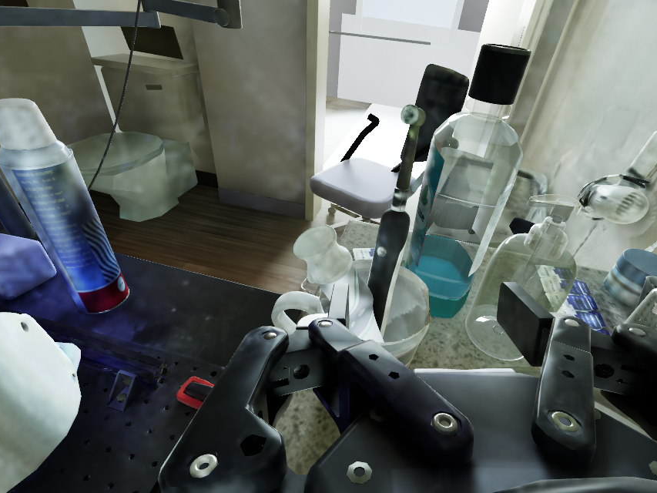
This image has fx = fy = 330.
To face the spray can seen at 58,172 head-on, the hand should translate 0.37 m to the left and 0.04 m up.
To center pixel 192,373 on the tool axis, the gripper moves 0.24 m to the left and 0.19 m down.
Along where the gripper points, the separation between its tips and the spray can is 0.21 m.
In the gripper's forward direction, the gap from the tips to the round jar seen at 627,293 measures 0.25 m.
For the tool tip to get to pixel 25,192, move it 0.40 m to the left, 0.02 m up and 0.20 m forward.
Checking pixel 55,196 against the mouthwash bottle seen at 450,239, the one nearer my gripper is the mouthwash bottle seen at 450,239.
Counting only the direction the gripper points, pixel 192,373 is ahead of the jaw tips by 0.18 m.
